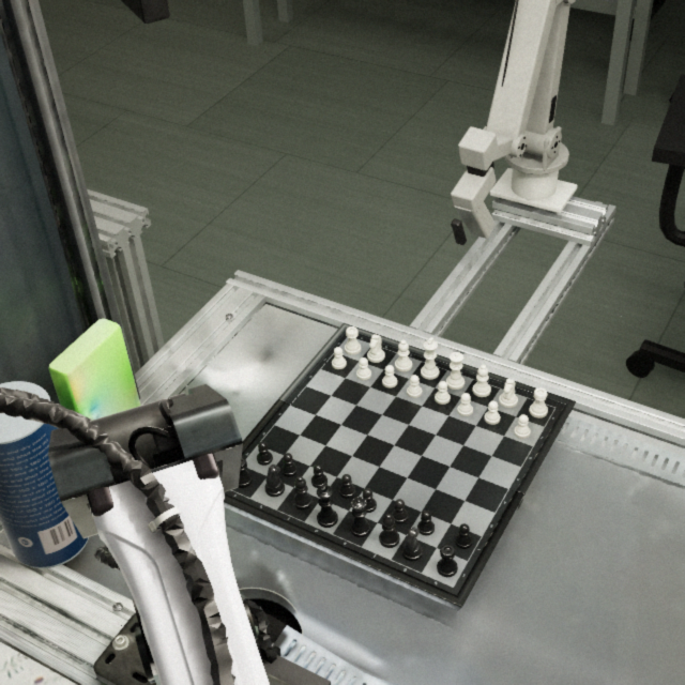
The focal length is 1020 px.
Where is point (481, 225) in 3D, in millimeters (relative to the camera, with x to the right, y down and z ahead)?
(163, -138, 1197)

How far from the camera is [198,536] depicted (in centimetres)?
48.1

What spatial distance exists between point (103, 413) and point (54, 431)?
493mm

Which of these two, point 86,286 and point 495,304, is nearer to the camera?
point 86,286

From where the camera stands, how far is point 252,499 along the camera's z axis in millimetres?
1019

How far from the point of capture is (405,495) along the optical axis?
1.013 meters

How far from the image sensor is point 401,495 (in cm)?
101.3

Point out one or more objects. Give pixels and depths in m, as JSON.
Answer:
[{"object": "black queen", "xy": [358, 527], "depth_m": 0.973}]

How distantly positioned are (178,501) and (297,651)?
47.6cm

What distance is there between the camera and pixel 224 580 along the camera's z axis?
1.564ft

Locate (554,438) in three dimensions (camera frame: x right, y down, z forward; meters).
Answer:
(0.221, 0.100, 1.056)

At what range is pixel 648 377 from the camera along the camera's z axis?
7.280 ft

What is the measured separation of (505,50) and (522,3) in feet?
0.177

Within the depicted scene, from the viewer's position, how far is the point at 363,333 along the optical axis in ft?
3.915

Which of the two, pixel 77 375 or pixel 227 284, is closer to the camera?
pixel 77 375

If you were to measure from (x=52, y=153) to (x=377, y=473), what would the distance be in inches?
17.36

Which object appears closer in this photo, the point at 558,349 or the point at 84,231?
the point at 84,231

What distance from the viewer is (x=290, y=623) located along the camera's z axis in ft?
3.207
